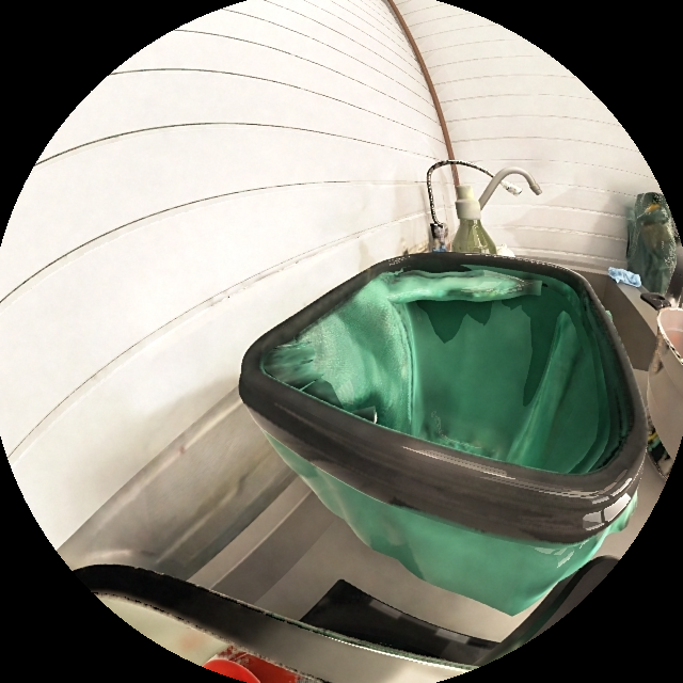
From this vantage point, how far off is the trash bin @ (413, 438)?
~5.3 centimeters
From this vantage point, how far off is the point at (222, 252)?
~20.6 centimeters
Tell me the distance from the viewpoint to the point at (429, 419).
~24.6 centimeters
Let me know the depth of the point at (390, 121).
~44.3 centimeters
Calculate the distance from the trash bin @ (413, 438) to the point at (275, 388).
~4.8 centimeters
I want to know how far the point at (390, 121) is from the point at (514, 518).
~74.2 centimeters
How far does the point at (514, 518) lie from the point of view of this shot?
~3.4 centimeters
